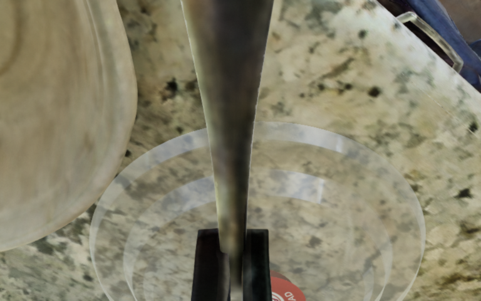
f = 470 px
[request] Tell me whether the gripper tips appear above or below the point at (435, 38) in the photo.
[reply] below
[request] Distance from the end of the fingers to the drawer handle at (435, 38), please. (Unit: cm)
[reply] 28.5 cm
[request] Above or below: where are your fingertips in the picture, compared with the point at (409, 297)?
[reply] above
